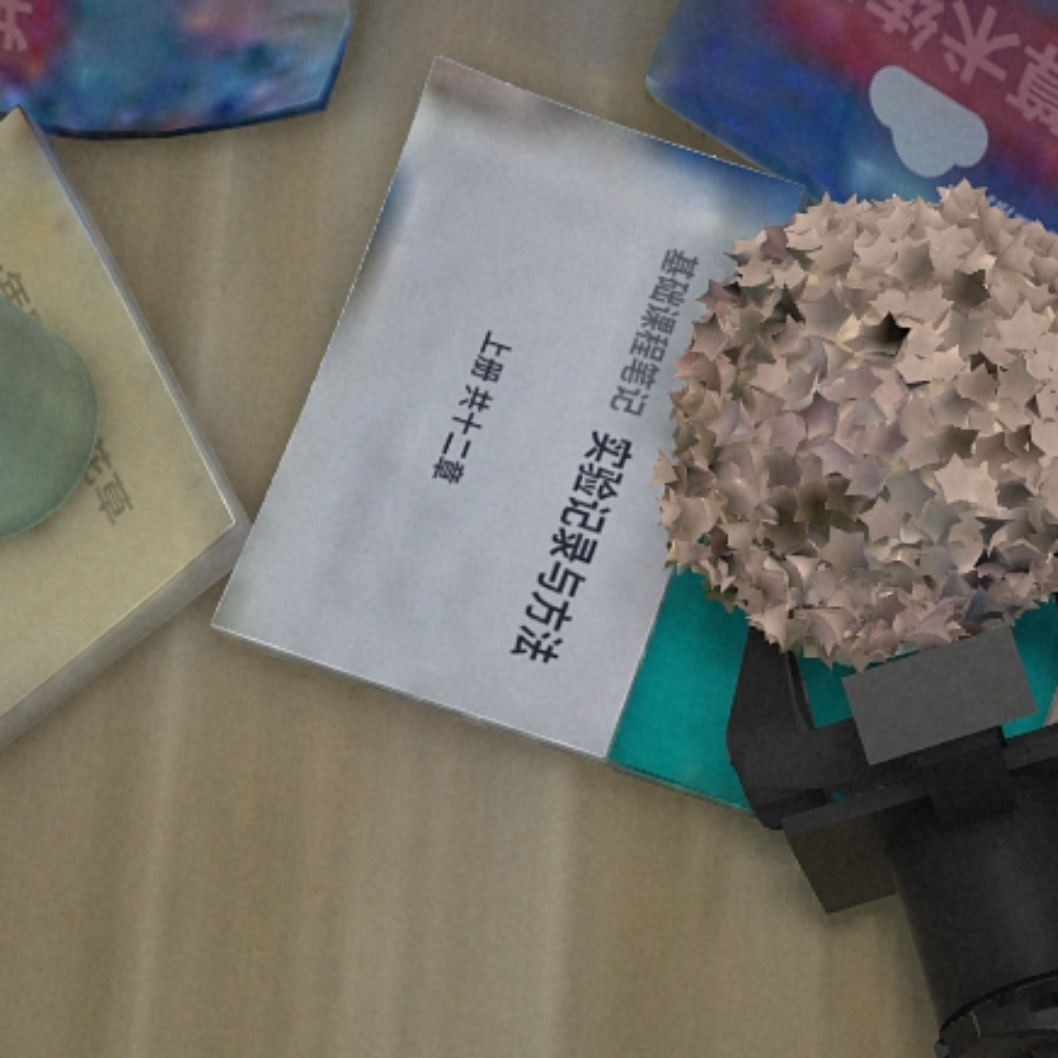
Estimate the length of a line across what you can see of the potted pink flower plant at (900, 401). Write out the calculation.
Real size ≈ 13.1 cm
Opposite edges: (808, 657), (977, 189)
Size in the image = √((977 − 808)² + (657 − 189)²) = 498 px
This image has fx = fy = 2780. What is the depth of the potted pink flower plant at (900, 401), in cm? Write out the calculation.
Depth = focal length × real size ÷ size in the image = 2780 × 13.1 ÷ 498 = 73.1 cm
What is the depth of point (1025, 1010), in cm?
69.0
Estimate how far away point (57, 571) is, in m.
0.921
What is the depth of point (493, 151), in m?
0.931
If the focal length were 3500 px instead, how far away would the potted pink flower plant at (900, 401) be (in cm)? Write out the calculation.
Depth = focal length × real size ÷ size in the image = 3500 × 13.1 ÷ 498 = 92.1 cm
